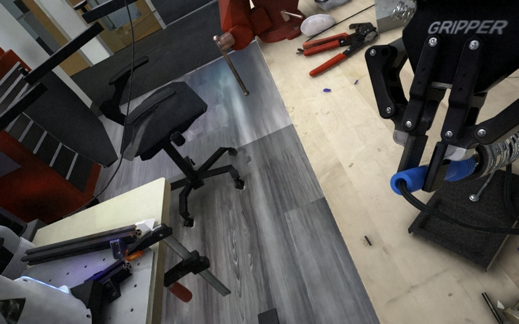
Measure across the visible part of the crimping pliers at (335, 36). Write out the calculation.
Physical span ≈ 16.3 cm
Edges: (303, 48), (371, 23)
Apparent span = √((371 − 303)² + (48 − 23)²) = 72 px
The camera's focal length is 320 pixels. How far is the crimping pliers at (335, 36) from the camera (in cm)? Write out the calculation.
Distance from the camera = focal length × physical span / apparent span = 320 × 16.3 / 72 = 72.4 cm
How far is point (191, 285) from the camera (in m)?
1.606
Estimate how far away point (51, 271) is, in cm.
63.8
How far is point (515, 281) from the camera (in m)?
0.323
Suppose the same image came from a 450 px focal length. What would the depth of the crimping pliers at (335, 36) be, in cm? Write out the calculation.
Distance from the camera = focal length × physical span / apparent span = 450 × 16.3 / 72 = 101.9 cm
